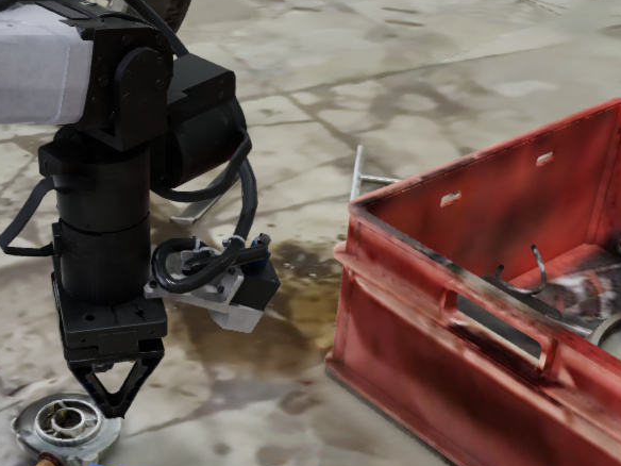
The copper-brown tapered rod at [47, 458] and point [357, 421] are twenty-eight centimetres apart.
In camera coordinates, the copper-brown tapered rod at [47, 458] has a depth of eighty-nine centimetres.
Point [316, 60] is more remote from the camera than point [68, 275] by one hundred one centimetres.
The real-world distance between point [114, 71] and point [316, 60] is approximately one hundred twelve centimetres.
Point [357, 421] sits one hundred centimetres from the camera.
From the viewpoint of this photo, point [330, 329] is one hundred eleven centimetres away.
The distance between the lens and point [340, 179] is one hundred thirty-nine centimetres.
